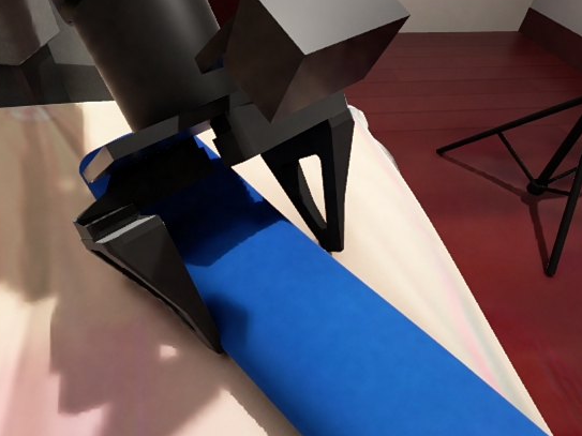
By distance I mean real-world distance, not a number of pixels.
How far from the spot at pixel (306, 146) is the spot at pixel (483, 136)?
105.7 centimetres

How far from the spot at pixel (179, 206) is the spot at pixel (86, 369)?
9.2 centimetres

How far from the spot at pixel (222, 110) is the spot at pixel (41, 265)?
14.9 centimetres

depth of the spot at pixel (179, 206)
20.4 centimetres

Compute the depth difference, the spot at pixel (483, 136) minus the spot at pixel (306, 146).
89.0 centimetres

How far is the spot at pixel (86, 369) from where the picture was taken?
16.8 centimetres

